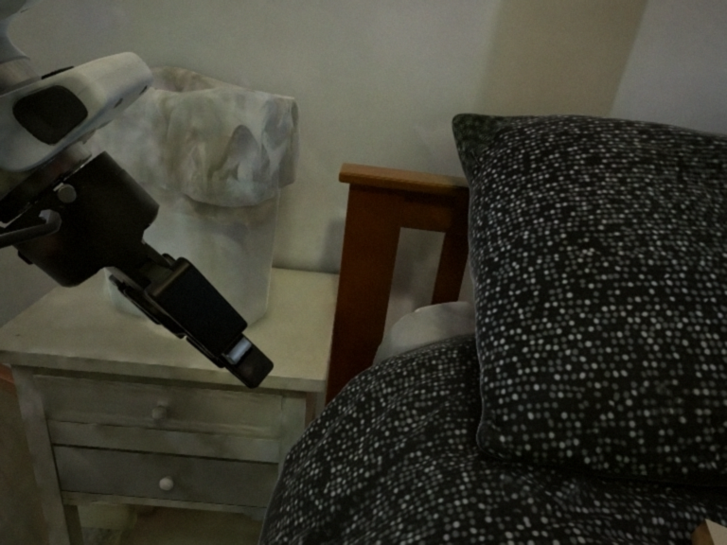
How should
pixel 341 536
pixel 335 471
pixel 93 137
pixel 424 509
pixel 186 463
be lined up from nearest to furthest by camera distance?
pixel 424 509 < pixel 341 536 < pixel 335 471 < pixel 93 137 < pixel 186 463

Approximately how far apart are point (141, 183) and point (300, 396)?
1.017 ft

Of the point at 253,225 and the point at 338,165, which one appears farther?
the point at 338,165

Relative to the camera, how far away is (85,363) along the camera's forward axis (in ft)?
1.856

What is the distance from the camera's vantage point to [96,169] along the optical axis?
0.273 meters

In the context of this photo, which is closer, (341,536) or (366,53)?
(341,536)

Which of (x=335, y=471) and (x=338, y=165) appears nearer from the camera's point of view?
(x=335, y=471)

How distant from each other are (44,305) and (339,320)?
396 millimetres

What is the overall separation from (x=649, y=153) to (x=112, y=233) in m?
0.494

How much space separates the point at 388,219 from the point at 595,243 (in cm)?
27.9

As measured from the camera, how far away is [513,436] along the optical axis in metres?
0.381

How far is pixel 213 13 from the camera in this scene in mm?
695

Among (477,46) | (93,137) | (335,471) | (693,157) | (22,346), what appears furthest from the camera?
(477,46)

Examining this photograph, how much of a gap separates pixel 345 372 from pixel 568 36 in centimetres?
58.6

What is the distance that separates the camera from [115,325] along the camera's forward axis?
0.628 m

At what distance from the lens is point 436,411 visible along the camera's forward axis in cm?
46.3

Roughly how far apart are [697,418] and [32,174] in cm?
45.9

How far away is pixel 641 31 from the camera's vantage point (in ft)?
2.288

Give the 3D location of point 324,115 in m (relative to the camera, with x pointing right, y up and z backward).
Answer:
(-0.060, 0.238, -0.749)

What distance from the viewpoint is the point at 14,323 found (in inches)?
24.05

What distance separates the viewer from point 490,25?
696 mm

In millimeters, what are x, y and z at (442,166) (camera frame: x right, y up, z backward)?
(125, 168, -778)

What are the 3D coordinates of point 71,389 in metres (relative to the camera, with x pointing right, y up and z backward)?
(-0.355, -0.142, -0.599)
